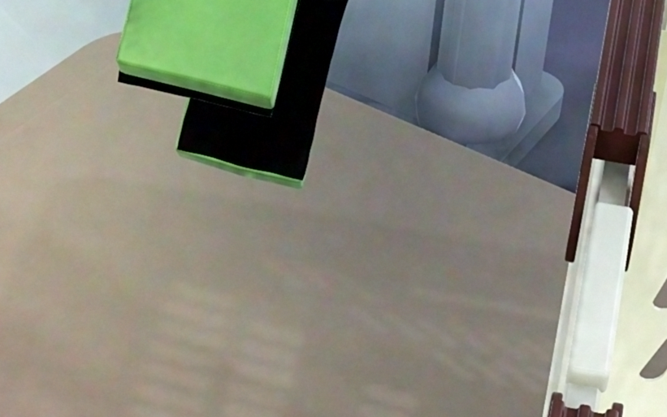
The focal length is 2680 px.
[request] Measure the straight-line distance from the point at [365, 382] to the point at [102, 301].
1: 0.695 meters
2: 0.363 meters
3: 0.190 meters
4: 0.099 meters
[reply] 4: 0.099 meters
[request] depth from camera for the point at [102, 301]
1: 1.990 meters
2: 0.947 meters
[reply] 2: 0.947 meters
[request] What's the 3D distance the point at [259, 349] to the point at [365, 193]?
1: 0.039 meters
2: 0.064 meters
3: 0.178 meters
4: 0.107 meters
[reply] 4: 0.107 meters
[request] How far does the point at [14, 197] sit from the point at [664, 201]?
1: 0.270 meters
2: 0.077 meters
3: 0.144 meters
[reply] 1: 0.270 meters
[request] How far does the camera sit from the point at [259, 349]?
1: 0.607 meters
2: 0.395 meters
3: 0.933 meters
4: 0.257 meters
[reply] 3: 0.933 meters
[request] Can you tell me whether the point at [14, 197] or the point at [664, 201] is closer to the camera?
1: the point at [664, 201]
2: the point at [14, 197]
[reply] 1: the point at [664, 201]
